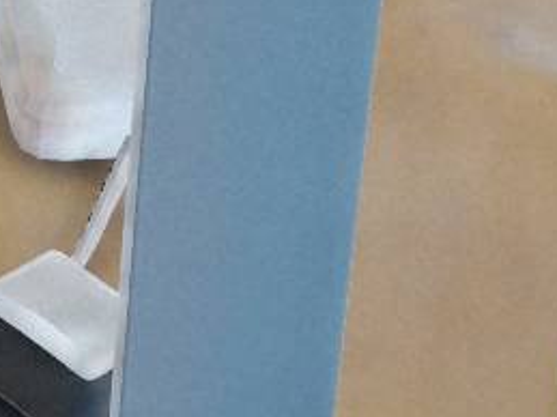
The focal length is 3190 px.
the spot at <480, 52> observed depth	31.1 inches
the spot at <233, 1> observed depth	10.5 inches
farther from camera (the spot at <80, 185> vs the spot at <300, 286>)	the spot at <80, 185>
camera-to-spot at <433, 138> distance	30.0 inches
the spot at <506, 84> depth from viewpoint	30.7 inches
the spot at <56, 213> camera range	28.6 inches
